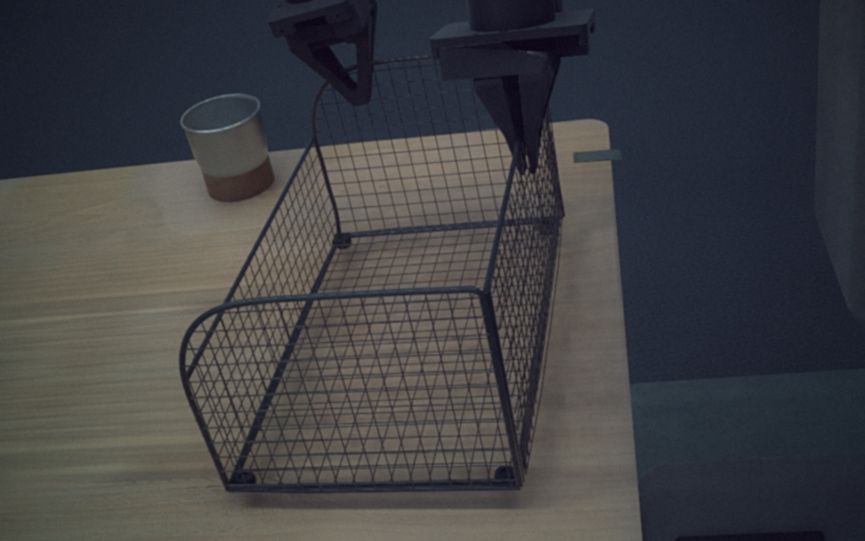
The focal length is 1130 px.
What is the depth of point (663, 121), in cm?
234.8
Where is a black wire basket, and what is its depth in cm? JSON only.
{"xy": [500, 481], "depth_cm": 71.4}
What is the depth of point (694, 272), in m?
1.896
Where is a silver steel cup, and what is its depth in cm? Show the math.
Position in the image: (242, 153)
Endpoints: (217, 97), (238, 201)
Apparent span = sqrt((238 - 217)**2 + (201 - 97)**2) = 106 px
True span ~ 11.0 cm
Distance = focal length * true span / apparent span = 1130 * 11.0 / 106 = 117.3 cm
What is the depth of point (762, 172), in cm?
212.3
